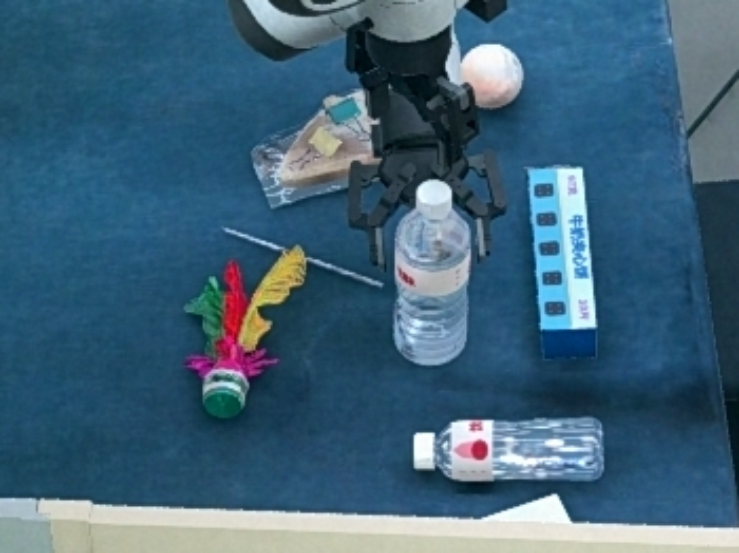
grip width for the blue cookie box at (x=560, y=197) = 5 cm.
the blue cookie box at (x=560, y=197) depth value = 406 cm.
depth of the colourful feather shuttlecock = 390 cm.
